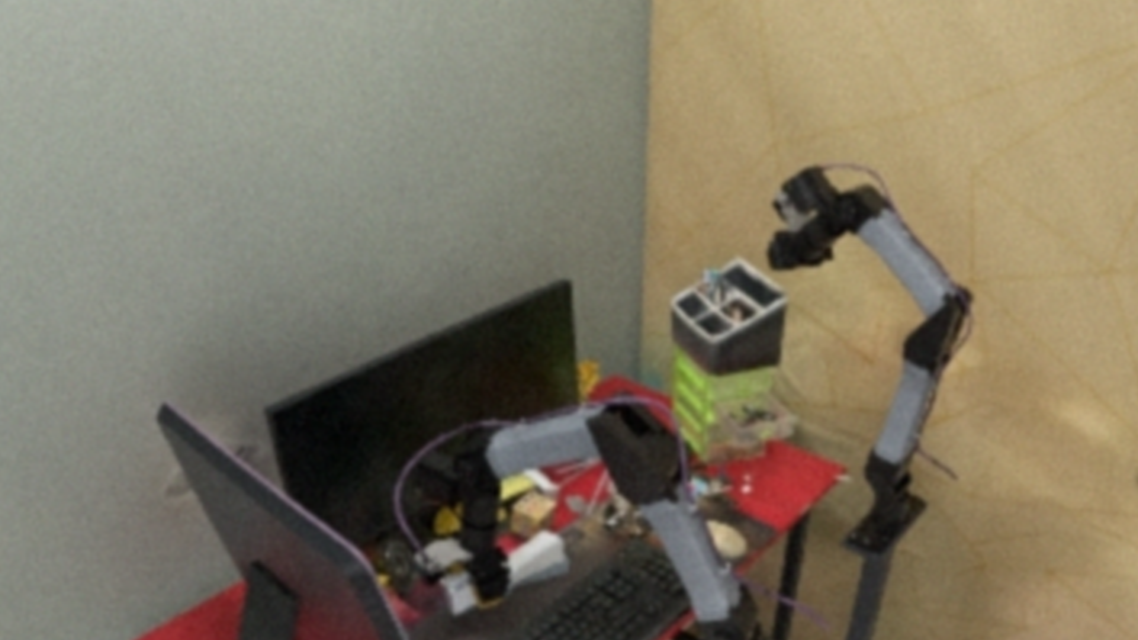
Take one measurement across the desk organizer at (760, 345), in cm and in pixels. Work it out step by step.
Real size ≈ 21.7 cm
Edge pixels: (672, 316), (783, 316)
Size in pixels = 783 − 672 = 111 px
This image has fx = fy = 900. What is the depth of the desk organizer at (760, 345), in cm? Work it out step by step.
Distance from the camera = focal length × real size ÷ size in pixels = 900 × 21.7 ÷ 111 = 175.9 cm
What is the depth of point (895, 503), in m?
1.543
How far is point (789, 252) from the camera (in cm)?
152.8
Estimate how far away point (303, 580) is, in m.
0.994
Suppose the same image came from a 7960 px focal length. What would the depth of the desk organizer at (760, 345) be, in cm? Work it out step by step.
Distance from the camera = focal length × real size ÷ size in pixels = 7960 × 21.7 ÷ 111 = 1556.1 cm
